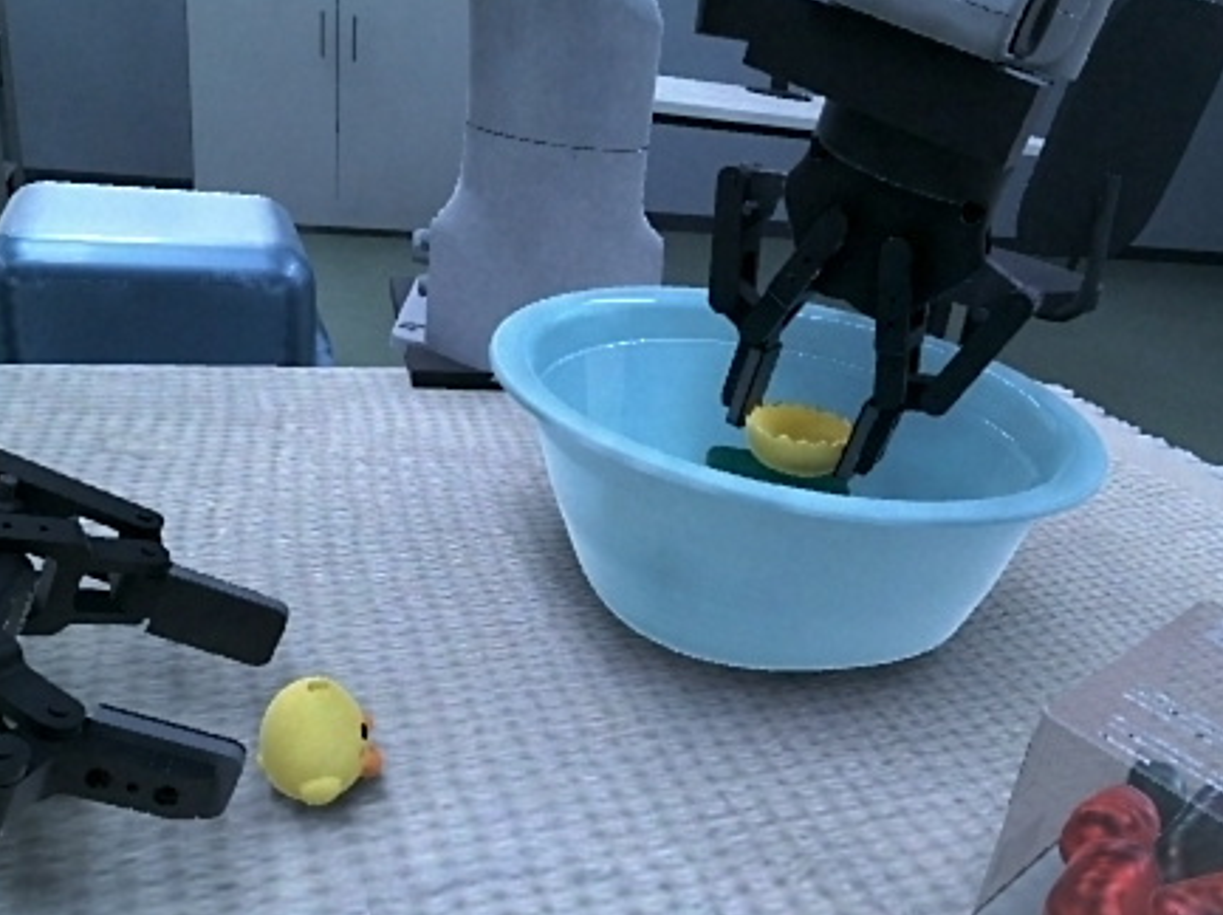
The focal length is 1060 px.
3D distance between the small yellow cup at (x=786, y=427) and the yellow toy duck at (x=312, y=763) ... 25.6 cm
the clear plastic box at (x=1193, y=902) camera depth ... 25.5 cm
width of the yellow toy duck at (x=312, y=763) ... 3.1 cm
